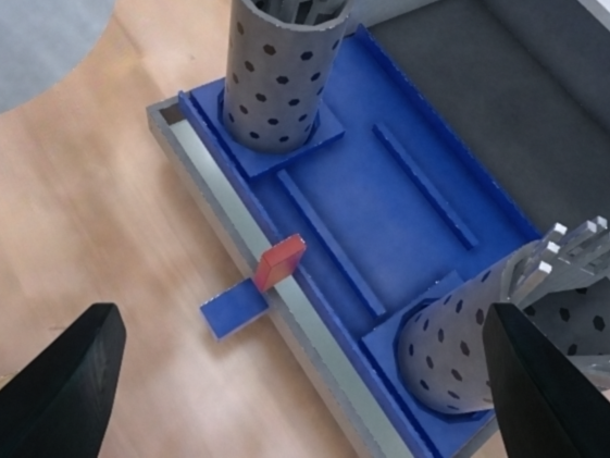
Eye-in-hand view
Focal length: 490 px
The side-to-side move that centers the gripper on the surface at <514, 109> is 15.3 cm to the right.
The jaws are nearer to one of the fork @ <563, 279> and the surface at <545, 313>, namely the fork @ <563, 279>.
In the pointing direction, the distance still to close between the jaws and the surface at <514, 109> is 29.0 cm.
